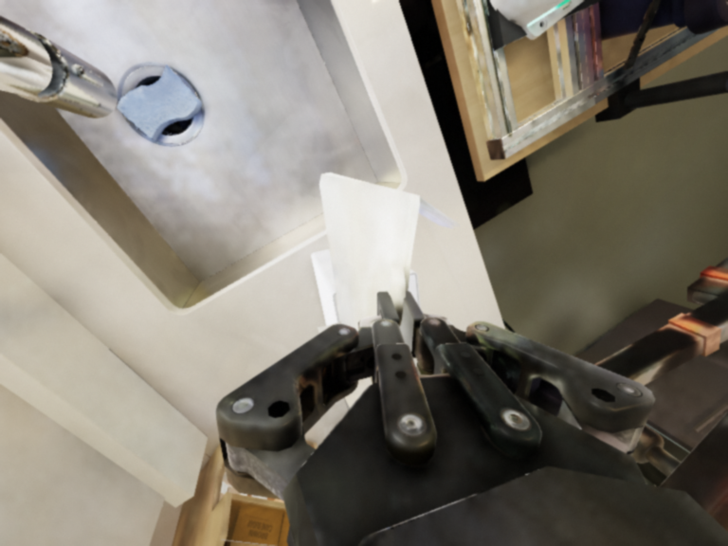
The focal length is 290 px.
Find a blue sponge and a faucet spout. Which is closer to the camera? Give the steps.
Blue sponge: at (178, 104), depth ≈ 48.3 cm
Faucet spout: at (65, 80), depth ≈ 13.5 cm
Compare the depths: 13.5 < 48.3
Closer to the camera: faucet spout
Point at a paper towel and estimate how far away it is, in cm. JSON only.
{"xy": [365, 246], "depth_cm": 18.8}
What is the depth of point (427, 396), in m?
0.087
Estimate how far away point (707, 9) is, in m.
0.390
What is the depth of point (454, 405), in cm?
8.4
